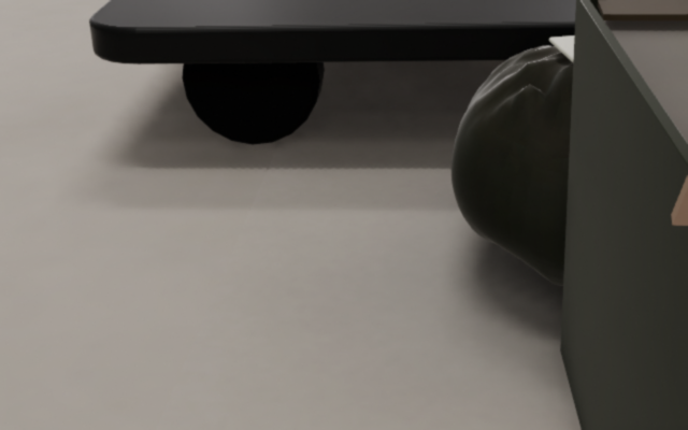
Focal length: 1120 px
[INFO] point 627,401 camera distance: 46.1 centimetres
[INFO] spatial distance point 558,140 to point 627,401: 21.4 centimetres
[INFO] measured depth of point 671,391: 38.5 centimetres
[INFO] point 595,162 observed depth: 52.5 centimetres
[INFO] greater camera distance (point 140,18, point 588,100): point 140,18
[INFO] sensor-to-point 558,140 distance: 63.9 centimetres
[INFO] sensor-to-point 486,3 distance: 90.6 centimetres
